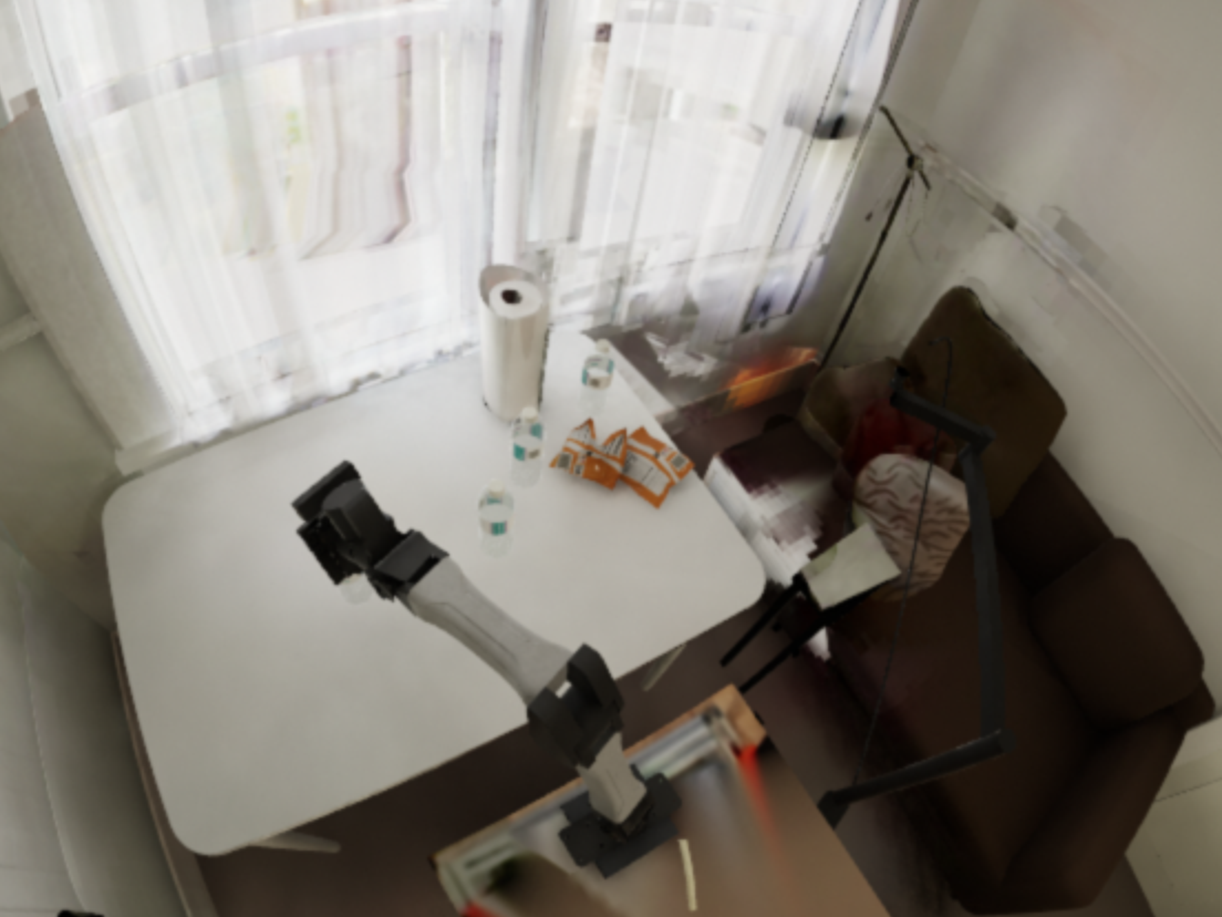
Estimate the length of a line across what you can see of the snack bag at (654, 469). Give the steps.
Actual size ≈ 12.1 cm
Edges: (626, 448), (674, 484)
Apparent size = √((674 − 626)² + (484 − 448)²) = 60 px
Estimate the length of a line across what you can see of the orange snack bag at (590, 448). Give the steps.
Actual size ≈ 12.1 cm
Edges: (566, 439), (624, 461)
Apparent size = √((624 − 566)² + (461 − 439)²) = 62 px
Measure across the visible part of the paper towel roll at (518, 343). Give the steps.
Actual size ≈ 12.0 cm
Edges: (480, 343), (544, 343)
Apparent size = 544 − 480 = 64 px
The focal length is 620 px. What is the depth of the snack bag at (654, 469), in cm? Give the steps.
Depth = focal length × actual size ÷ apparent size = 620 × 12.1 ÷ 60 = 125.0 cm
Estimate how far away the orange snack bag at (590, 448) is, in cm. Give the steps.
Depth = focal length × actual size ÷ apparent size = 620 × 12.1 ÷ 62 = 121.0 cm
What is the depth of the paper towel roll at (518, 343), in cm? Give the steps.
Depth = focal length × actual size ÷ apparent size = 620 × 12.0 ÷ 64 = 116.2 cm
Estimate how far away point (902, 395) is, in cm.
85.4
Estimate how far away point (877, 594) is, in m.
1.575
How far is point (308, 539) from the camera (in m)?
0.760
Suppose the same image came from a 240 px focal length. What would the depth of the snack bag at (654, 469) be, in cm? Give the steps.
Depth = focal length × actual size ÷ apparent size = 240 × 12.1 ÷ 60 = 48.4 cm
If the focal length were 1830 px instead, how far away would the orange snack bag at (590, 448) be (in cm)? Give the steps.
Depth = focal length × actual size ÷ apparent size = 1830 × 12.1 ÷ 62 = 357.1 cm
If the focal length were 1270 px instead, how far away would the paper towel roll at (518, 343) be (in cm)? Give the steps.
Depth = focal length × actual size ÷ apparent size = 1270 × 12.0 ÷ 64 = 238.1 cm
